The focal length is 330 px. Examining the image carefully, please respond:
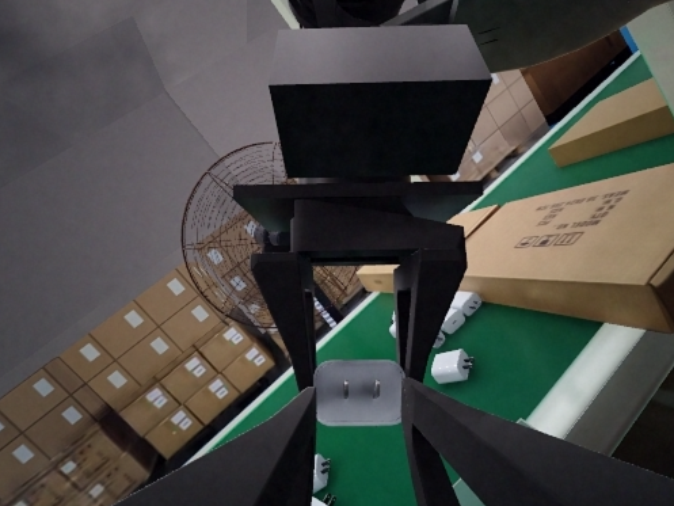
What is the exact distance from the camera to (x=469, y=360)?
458mm

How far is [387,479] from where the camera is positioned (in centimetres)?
39.9

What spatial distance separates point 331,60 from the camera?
65mm

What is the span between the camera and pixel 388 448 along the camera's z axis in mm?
439

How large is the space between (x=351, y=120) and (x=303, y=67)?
0.014 m

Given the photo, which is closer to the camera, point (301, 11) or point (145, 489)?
point (145, 489)

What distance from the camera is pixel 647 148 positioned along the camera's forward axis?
653 millimetres

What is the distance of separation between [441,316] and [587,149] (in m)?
0.897

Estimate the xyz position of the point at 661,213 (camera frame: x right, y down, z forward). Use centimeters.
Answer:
(37.3, -4.5, 37.3)

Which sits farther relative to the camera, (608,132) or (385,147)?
(608,132)

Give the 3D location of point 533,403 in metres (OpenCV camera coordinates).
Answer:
(0.217, 0.166, 0.357)

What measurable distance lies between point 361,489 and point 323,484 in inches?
2.58

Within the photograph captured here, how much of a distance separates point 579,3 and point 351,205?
15.2cm

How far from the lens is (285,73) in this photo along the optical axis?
0.207 feet

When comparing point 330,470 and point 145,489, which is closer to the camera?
point 145,489

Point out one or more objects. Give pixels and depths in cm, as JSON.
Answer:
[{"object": "shut box", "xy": [615, 121], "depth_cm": 71.5}, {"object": "white charger plug", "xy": [450, 369], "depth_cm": 45.0}]

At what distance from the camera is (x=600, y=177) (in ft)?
2.239

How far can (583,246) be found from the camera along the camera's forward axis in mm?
417
